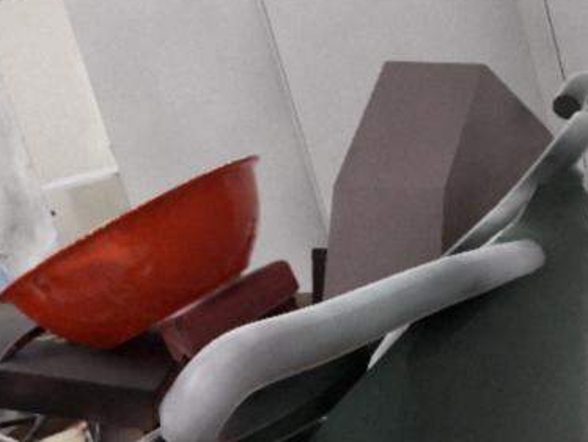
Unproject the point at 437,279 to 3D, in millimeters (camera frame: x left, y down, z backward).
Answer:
(-40, 16, -233)

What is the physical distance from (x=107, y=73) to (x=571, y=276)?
1.440 metres

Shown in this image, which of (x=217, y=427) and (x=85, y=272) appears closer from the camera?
(x=217, y=427)

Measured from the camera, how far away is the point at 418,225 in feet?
1.124

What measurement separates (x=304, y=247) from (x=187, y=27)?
17.30 inches

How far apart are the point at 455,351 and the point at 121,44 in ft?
4.718

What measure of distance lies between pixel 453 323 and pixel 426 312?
0.020m

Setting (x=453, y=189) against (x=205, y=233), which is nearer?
(x=453, y=189)

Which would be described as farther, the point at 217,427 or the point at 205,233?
the point at 205,233

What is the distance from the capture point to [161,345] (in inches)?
19.16

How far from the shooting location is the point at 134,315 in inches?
16.38

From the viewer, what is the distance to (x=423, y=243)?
0.340 metres

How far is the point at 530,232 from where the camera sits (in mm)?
296

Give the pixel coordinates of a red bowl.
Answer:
[198,228]

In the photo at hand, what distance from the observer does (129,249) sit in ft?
1.302

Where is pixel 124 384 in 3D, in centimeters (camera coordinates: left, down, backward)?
(8.5, 8.2, -42.8)

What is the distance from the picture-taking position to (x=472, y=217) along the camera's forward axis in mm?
361

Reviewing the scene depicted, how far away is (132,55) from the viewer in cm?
157.1
